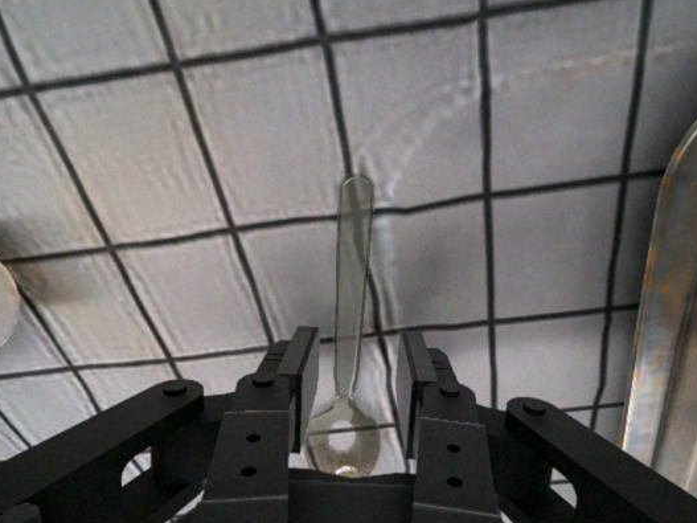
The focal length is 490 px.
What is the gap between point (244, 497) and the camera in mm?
71

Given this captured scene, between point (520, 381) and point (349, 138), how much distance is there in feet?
0.361

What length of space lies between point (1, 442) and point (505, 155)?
0.224 meters

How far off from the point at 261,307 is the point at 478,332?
7.4 centimetres

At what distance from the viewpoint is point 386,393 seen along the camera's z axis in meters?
0.185

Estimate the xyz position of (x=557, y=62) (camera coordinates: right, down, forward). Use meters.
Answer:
(0.051, -0.049, 0.118)

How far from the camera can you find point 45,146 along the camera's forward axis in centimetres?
13.7

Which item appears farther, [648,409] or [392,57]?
[648,409]

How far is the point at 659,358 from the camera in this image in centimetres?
14.7

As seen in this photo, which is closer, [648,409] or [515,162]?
[515,162]

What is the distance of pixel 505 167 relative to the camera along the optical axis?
0.135m

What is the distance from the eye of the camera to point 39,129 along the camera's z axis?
13.4cm

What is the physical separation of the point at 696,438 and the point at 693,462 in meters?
0.016

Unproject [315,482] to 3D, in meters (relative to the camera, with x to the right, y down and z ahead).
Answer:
(-0.005, 0.037, 0.084)

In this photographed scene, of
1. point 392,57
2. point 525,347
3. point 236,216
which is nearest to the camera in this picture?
point 392,57

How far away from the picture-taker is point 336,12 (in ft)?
0.380

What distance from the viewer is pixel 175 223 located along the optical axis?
0.487 ft
